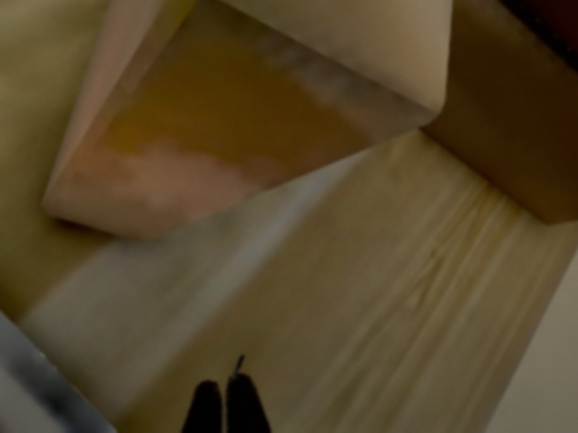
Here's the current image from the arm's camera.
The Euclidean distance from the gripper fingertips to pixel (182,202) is 5.8cm.
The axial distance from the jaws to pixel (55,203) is 8.4cm.
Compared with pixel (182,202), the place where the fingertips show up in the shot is lower.
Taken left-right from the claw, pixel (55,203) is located 5.8cm left.
